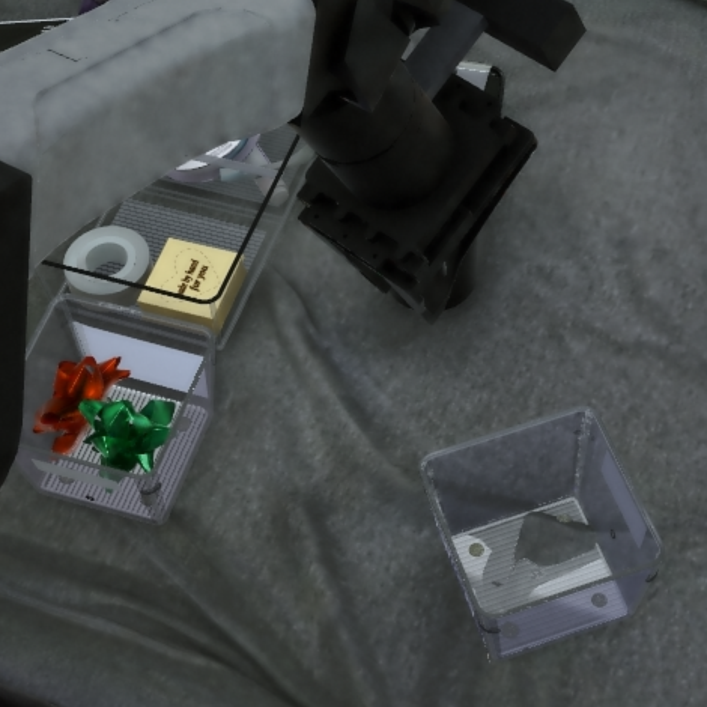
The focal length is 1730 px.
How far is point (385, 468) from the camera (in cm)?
97.9
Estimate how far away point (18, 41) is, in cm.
118.9
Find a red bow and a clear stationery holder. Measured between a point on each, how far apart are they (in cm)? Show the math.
Red bow: pixel (97, 385), depth: about 96.7 cm
Clear stationery holder: pixel (588, 468), depth: about 93.1 cm
Difference in the image plane: about 27.4 cm
Depth difference = 96.7 - 93.1 = 3.6 cm
Straight-line distance = sqrt(difference in the image plane^2 + depth difference^2) = sqrt(27.4^2 + 3.6^2) = 27.6 cm
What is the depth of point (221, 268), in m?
1.044
